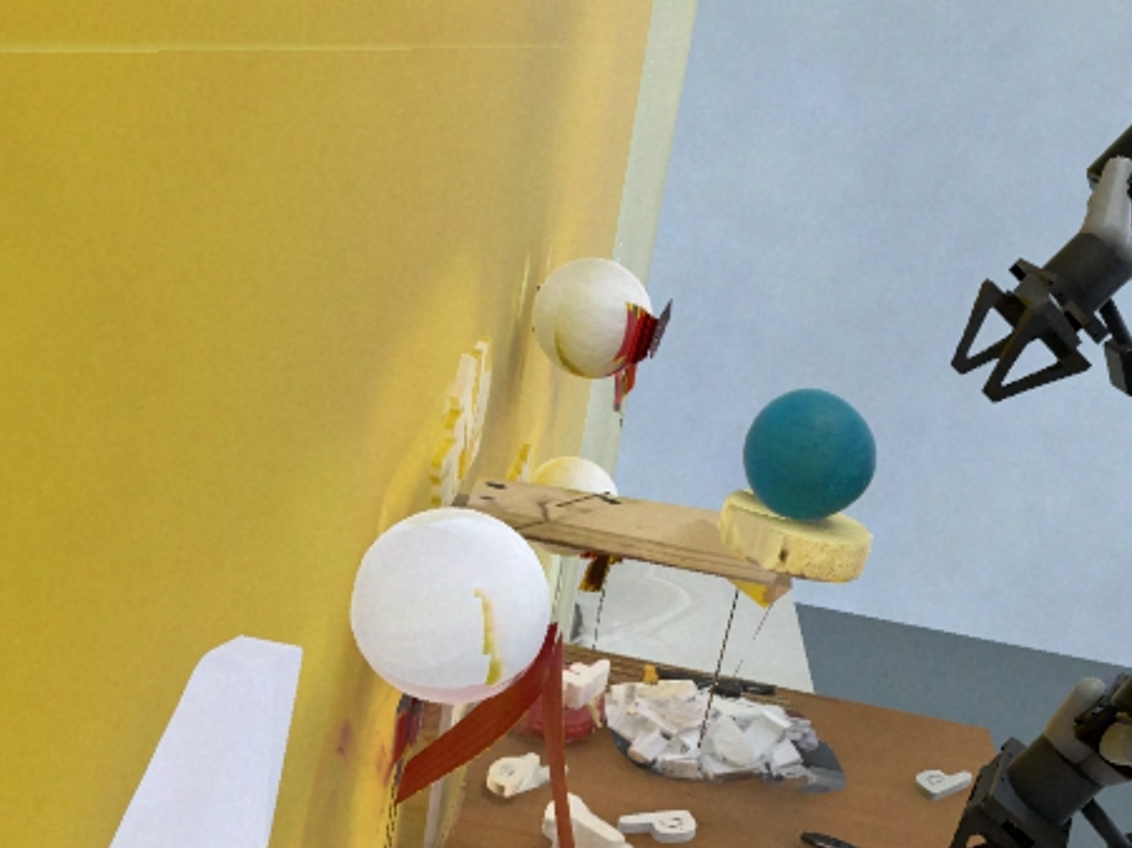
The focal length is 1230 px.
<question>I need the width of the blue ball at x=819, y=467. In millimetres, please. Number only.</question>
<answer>81</answer>
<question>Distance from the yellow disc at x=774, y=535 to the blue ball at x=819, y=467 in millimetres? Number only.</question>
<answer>49</answer>
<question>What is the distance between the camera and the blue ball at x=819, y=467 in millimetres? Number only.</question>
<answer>741</answer>
